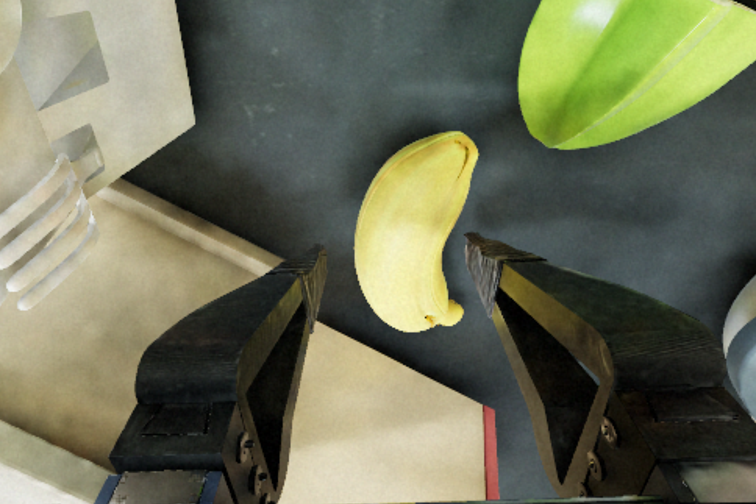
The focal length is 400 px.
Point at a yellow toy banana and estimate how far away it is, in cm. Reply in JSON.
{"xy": [395, 291], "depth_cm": 14.2}
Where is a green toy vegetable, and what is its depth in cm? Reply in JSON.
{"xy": [658, 49], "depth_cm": 7.6}
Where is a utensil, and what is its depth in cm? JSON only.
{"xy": [19, 247], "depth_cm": 7.3}
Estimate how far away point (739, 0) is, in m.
0.102
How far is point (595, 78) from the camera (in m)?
0.089
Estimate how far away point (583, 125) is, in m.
0.094
